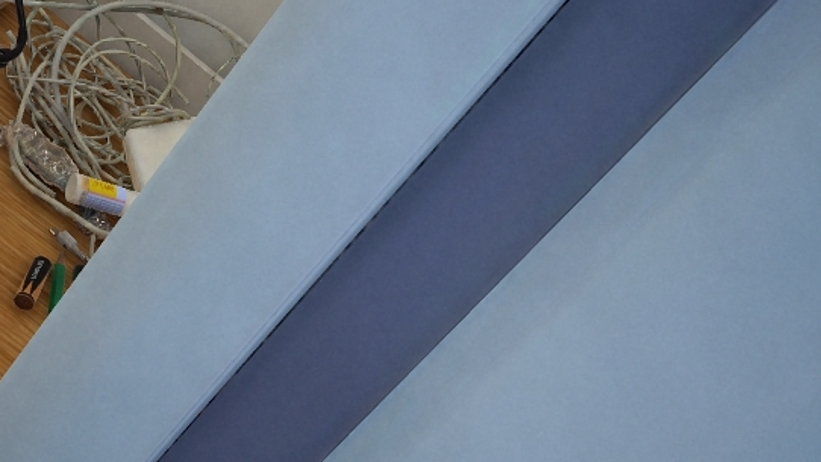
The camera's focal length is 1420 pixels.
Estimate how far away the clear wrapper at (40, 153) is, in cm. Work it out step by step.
Physical size ~ 6.4 cm
Edges: (8, 124), (69, 178)
Size in the image = sqrt((69 - 8)**2 + (178 - 124)**2) = 81 px
Depth = focal length * physical size / size in the image = 1420 * 6.4 / 81 = 112.2 cm
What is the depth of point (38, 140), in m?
1.098
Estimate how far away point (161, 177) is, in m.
0.494
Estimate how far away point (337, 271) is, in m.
0.478
